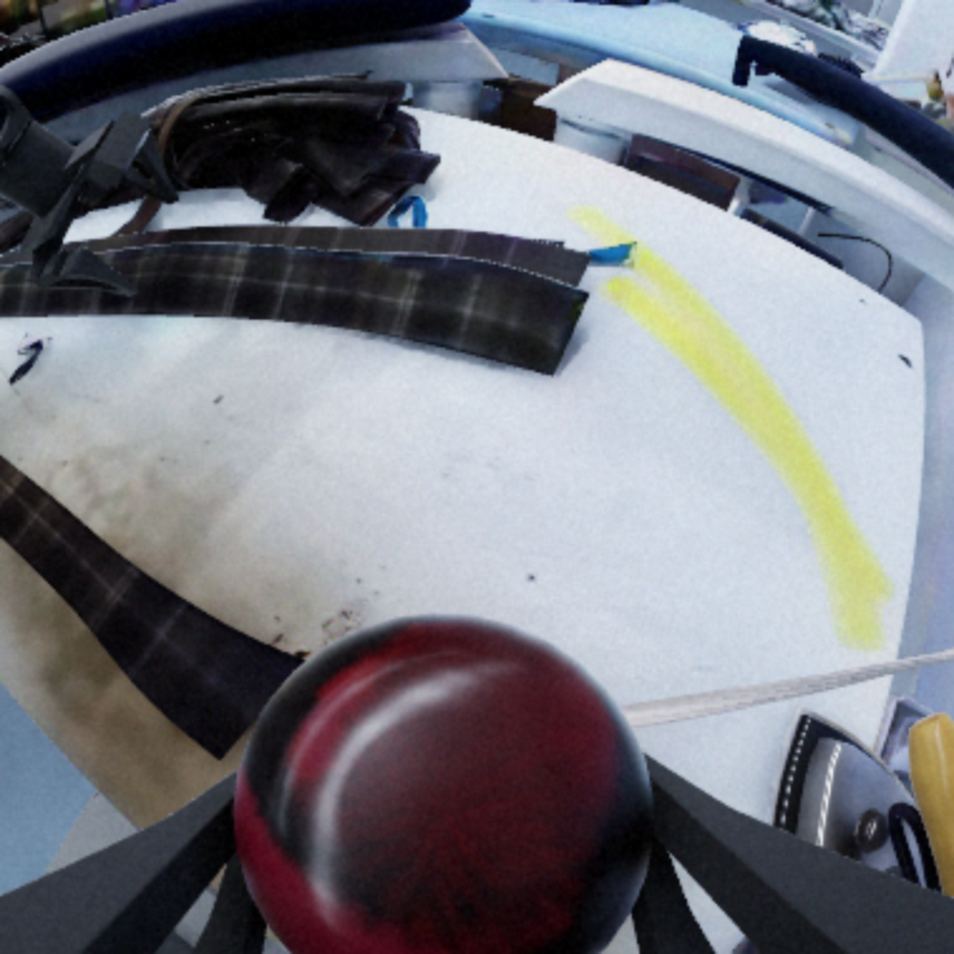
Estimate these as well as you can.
> Quick sanity check: is the tartan strap at (275, 283) closer than 20 centimeters to the end effector tips? (Y/N)
N
> lateral delta fingertips to the dark tartan strap at (164, 655)
Tell me briefly.
17.2 centimeters to the left, more or less.
> How far forward of the tool tip is the dark tartan strap at (164, 655), along the tool axis? Tell me briefly.
Around 18.7 centimeters forward.
